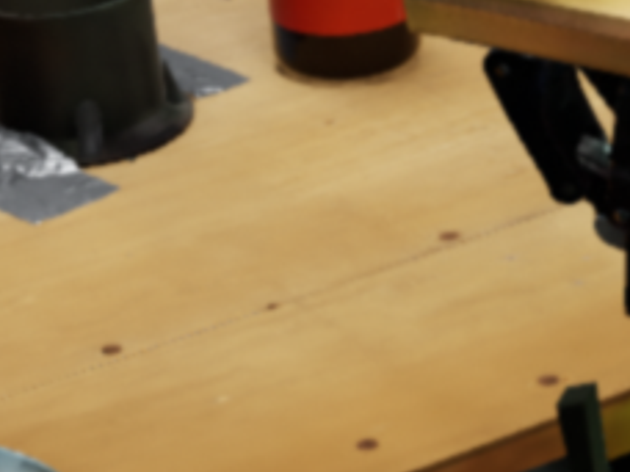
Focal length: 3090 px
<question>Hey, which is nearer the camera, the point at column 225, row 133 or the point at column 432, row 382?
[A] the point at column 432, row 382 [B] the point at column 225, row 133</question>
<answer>[A] the point at column 432, row 382</answer>
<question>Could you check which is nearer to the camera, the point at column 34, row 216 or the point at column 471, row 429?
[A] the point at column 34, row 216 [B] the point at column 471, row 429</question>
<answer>[B] the point at column 471, row 429</answer>
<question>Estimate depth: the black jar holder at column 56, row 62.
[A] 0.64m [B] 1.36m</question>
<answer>[B] 1.36m</answer>
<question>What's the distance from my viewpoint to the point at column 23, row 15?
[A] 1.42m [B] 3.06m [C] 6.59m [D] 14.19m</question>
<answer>[A] 1.42m</answer>
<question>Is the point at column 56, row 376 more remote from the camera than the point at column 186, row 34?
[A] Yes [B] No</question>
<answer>[B] No</answer>
